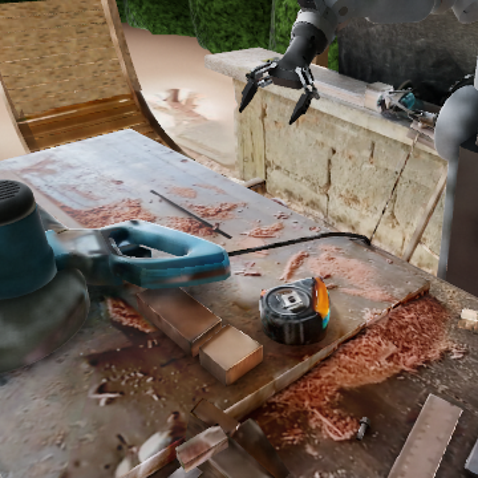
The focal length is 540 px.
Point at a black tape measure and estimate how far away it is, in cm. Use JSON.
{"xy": [308, 311], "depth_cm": 61.2}
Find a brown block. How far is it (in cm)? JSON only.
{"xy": [167, 315], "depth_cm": 61.9}
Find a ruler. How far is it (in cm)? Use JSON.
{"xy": [417, 453], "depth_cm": 52.7}
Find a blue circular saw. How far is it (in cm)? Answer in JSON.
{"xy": [11, 304], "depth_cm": 60.0}
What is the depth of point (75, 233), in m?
0.702
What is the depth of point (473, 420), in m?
0.570
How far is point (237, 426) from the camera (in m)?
0.470
